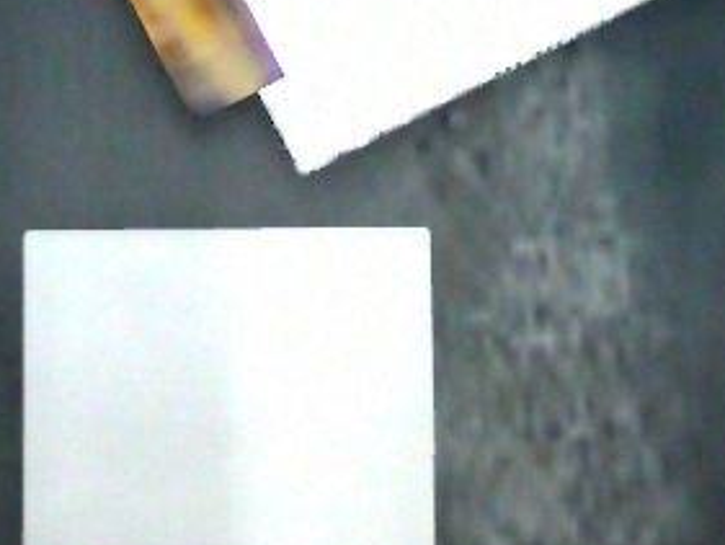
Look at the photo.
Give the 3D distance separating the surface at [393, 448] and the surface at [78, 213]. Roughly is fine. -> 4 centimeters
Give the 3D distance separating the surface at [669, 246] and the surface at [721, 411]. Roughly is fine. -> 2 centimeters
Give the 3D distance separating the surface at [476, 143] and the surface at [532, 437]. Roughly is fine. -> 3 centimeters
How far off is the surface at [78, 213] from whoever took this picture? Roughly is fine. -> 14 centimeters
In this picture, how far from the camera is the surface at [476, 143]? Roughly is fine. -> 15 centimeters
Let me know whether the surface at [721, 411] is farther from the camera than 10 centimeters. Answer yes or no. -> Yes
What's the distance to the surface at [643, 166] from the camera position? Roughly is fine. -> 15 centimeters
